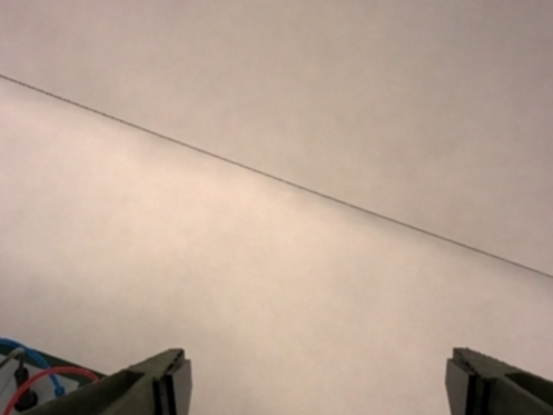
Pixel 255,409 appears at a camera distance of 43.8 cm.
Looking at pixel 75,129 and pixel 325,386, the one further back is pixel 75,129.
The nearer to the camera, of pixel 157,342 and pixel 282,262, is pixel 157,342.
